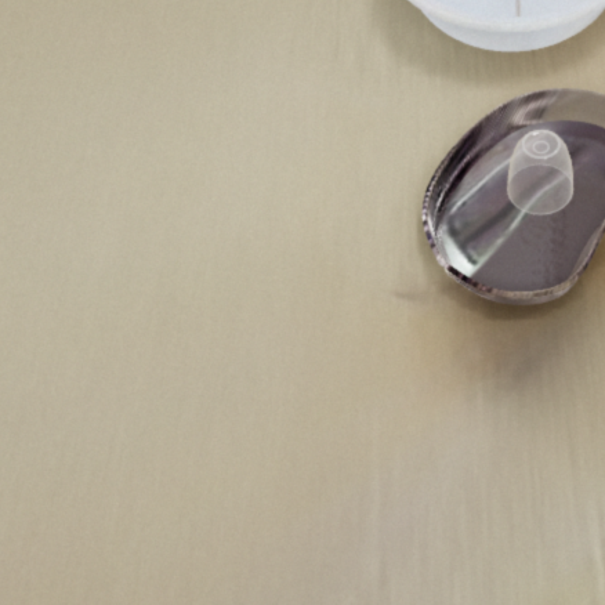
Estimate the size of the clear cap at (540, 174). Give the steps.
Real span ≈ 5.8 cm
Opposite edges: (540, 129), (540, 214)
Apparent span = 214 - 129 = 85 px
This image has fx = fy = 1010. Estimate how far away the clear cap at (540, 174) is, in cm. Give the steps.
Depth = focal length × real span / apparent span = 1010 × 5.8 / 85 = 68.9 cm
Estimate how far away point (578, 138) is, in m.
0.732
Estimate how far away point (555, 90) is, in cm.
73.2
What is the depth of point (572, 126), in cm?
74.0
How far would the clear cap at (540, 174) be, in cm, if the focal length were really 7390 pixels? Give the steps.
Depth = focal length × real span / apparent span = 7390 × 5.8 / 85 = 504.3 cm
